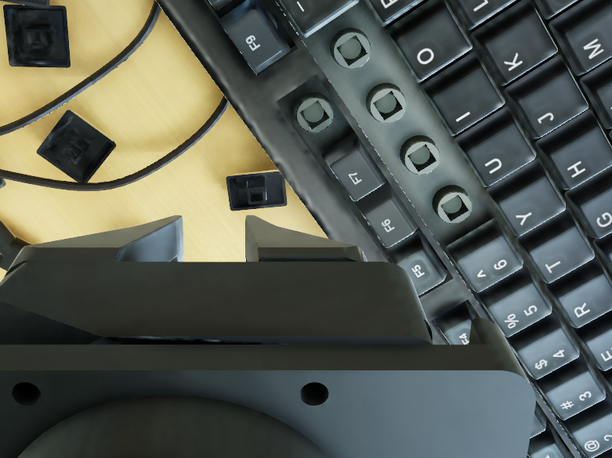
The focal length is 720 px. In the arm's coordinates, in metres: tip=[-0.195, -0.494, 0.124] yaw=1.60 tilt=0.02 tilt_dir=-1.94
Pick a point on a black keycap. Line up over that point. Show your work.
Black keycap: pixel (244, 185)
Going straight down, the gripper lands at: (220, 197)
Gap right in the image ~ 0.008 m
Gap up in the image ~ 0.006 m
Image right, in the arm's axes = (cos(yaw), sin(yaw)) = (cos(1.60), sin(1.60)) = (-0.029, 1.000)
Image up, in the arm's axes = (-sin(yaw), cos(yaw)) = (-1.000, -0.029)
Move = gap right * image right + gap up * image up = 0.008 * (-0.029, 1.000) + 0.006 * (-1.000, -0.029) = (-0.006, 0.008) m
Goal = tip + move = (-0.195, -0.494) + (-0.006, 0.008) = (-0.201, -0.486) m
Length of the move = sqrt((-0.006)**2 + 0.008**2) = 0.010 m
Lined up before the move (within 0.02 m)? 0.010 < 0.02, so yes
